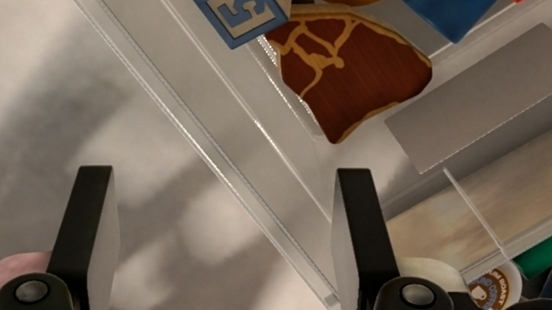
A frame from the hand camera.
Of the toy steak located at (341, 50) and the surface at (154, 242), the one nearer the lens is the toy steak located at (341, 50).
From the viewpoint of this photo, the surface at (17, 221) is 15.3 in away.
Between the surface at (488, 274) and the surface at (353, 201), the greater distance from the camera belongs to the surface at (488, 274).
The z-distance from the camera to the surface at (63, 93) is 14.2 in.
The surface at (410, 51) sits 14.2 in from the camera.
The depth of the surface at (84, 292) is 5.1 in.
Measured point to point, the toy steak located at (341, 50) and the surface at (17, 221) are 7.3 in apart.
